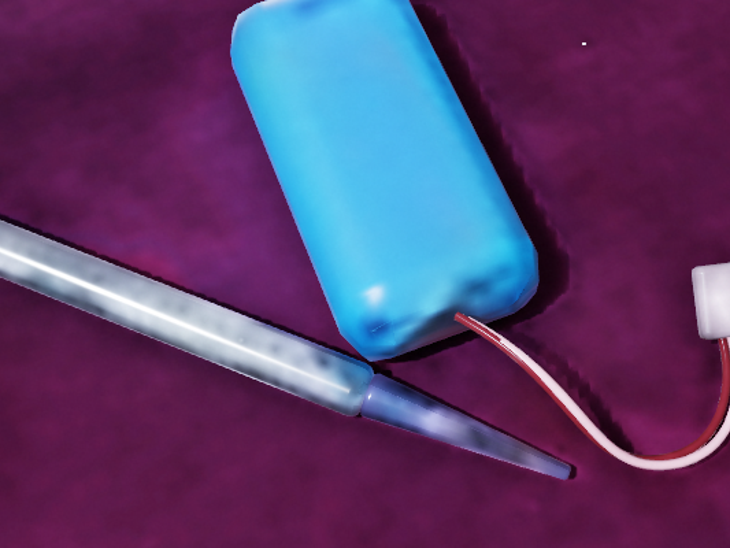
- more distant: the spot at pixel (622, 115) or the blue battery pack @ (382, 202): The spot at pixel (622, 115)
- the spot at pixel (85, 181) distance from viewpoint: 22.3 centimetres
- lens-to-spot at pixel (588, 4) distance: 24.4 centimetres
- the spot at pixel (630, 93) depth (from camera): 23.3 centimetres
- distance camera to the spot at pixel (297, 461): 19.7 centimetres
